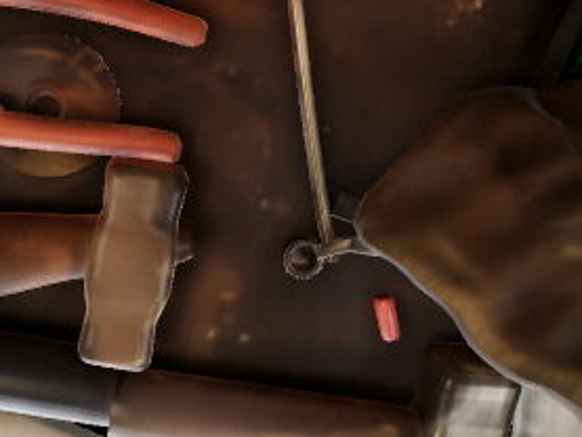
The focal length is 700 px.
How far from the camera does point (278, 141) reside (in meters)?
0.265

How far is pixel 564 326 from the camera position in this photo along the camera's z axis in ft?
0.742

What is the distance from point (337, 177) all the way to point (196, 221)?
0.185 ft

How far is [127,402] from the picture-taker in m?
0.259

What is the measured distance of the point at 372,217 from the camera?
24.7cm

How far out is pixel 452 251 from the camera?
23.3 centimetres

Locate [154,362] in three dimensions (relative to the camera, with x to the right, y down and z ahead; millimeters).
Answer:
(-55, 56, 285)

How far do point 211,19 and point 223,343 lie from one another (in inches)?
5.02

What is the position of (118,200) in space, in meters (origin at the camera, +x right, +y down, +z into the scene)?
(-0.060, -0.006, 0.238)

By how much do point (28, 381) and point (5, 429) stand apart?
26mm

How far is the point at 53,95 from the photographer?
240mm

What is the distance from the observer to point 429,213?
23.8 cm

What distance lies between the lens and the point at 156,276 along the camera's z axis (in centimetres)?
24.5

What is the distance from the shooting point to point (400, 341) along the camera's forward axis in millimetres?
300

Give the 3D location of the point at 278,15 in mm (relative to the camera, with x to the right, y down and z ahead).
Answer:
(-4, -74, 250)
